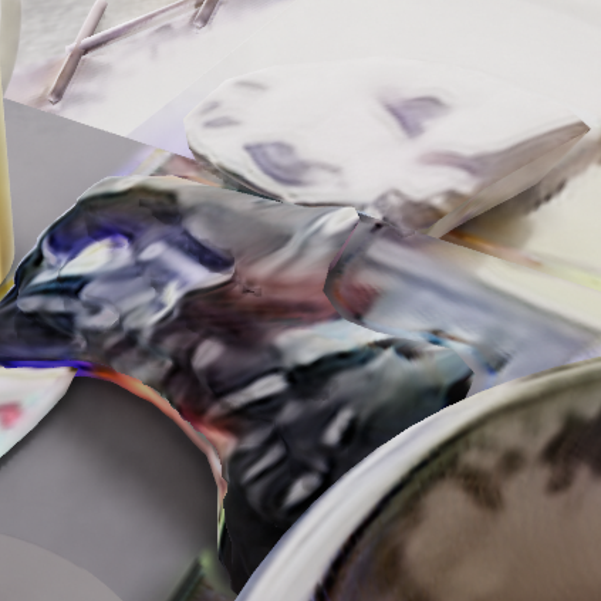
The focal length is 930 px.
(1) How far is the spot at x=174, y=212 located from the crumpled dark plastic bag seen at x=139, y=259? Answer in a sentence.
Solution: A string stretched from the spot at x=174, y=212 to the crumpled dark plastic bag seen at x=139, y=259 would measure 5.3 centimeters.
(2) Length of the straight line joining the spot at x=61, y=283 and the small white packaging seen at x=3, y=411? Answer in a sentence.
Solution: The distance of the spot at x=61, y=283 from the small white packaging seen at x=3, y=411 is about 6.5 centimeters.
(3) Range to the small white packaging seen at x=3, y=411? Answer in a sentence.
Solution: The picture puts the small white packaging seen at x=3, y=411 at a depth of 39.9 centimeters.
